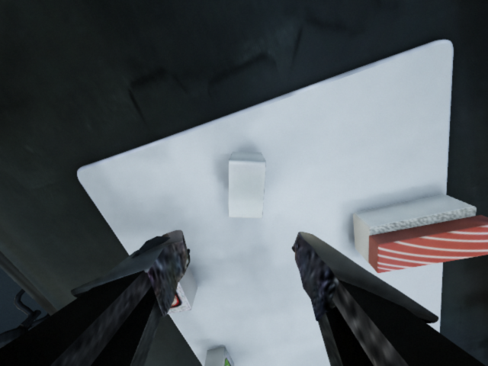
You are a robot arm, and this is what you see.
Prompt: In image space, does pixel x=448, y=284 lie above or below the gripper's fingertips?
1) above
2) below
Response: 2

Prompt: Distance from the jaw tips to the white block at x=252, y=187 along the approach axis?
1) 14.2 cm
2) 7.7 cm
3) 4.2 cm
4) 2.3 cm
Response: 4

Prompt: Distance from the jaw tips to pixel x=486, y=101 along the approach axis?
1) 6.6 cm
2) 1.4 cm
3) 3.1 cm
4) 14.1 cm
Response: 1

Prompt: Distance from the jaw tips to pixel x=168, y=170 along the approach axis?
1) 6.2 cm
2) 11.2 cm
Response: 1

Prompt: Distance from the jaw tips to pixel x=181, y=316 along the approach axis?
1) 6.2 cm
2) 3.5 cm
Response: 1

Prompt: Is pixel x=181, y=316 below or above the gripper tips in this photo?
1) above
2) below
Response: 2

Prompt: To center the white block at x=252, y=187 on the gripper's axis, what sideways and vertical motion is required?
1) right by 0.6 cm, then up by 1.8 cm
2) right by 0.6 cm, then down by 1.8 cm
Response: 1

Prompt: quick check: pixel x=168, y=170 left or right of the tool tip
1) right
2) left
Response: 2

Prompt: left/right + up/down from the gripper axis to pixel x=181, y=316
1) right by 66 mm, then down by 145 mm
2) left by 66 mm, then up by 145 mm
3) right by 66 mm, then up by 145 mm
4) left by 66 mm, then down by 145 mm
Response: 4

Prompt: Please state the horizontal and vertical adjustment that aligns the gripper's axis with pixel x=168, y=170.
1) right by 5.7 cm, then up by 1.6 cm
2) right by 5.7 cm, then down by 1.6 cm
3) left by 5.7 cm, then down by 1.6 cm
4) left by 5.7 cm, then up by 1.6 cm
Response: 4

